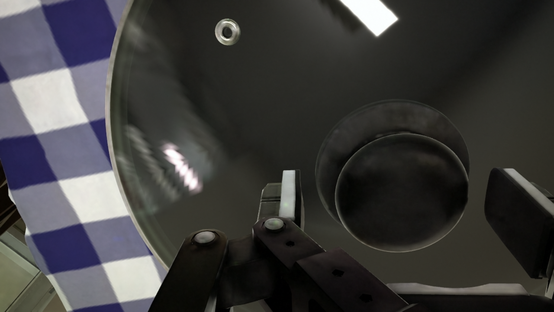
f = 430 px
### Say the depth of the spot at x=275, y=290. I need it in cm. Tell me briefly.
In camera coordinates, the spot at x=275, y=290 has a depth of 11.9 cm.

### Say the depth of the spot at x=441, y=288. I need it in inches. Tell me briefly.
From the viewpoint of this photo, the spot at x=441, y=288 is 3.8 in away.

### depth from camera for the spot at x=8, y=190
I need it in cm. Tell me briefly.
The camera is separated from the spot at x=8, y=190 by 33.9 cm.

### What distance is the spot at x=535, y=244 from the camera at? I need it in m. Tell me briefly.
The camera sees the spot at x=535, y=244 at a depth of 0.127 m.

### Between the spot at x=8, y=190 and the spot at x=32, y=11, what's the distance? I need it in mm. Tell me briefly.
The Euclidean distance from the spot at x=8, y=190 to the spot at x=32, y=11 measures 146 mm.

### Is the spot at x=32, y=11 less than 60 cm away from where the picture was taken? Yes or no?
yes

